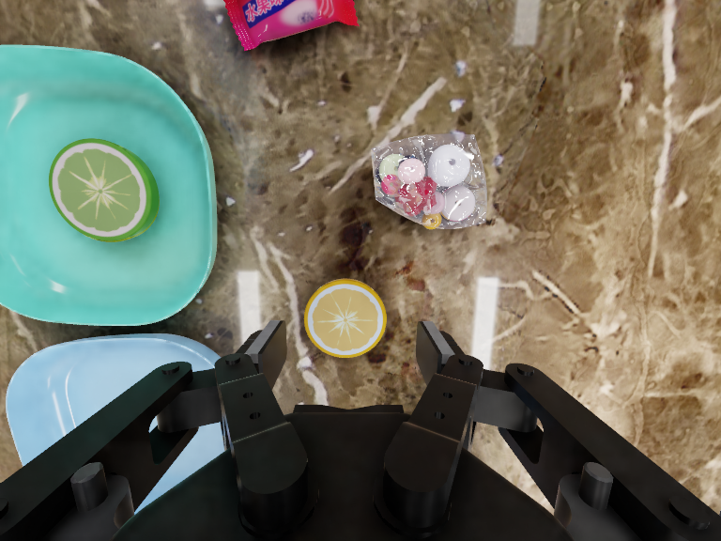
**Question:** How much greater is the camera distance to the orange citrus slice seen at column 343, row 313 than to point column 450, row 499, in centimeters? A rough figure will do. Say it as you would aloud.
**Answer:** twelve centimetres

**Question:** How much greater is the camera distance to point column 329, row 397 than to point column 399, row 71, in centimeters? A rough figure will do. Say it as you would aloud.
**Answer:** four centimetres

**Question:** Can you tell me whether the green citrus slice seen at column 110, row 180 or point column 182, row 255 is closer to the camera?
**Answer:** the green citrus slice seen at column 110, row 180

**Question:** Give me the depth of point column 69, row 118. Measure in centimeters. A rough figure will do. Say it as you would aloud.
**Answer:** sixteen centimetres

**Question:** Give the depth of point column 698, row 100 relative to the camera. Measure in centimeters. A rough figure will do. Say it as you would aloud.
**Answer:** seventeen centimetres

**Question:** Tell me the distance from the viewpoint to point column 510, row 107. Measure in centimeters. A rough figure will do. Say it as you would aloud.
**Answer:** sixteen centimetres

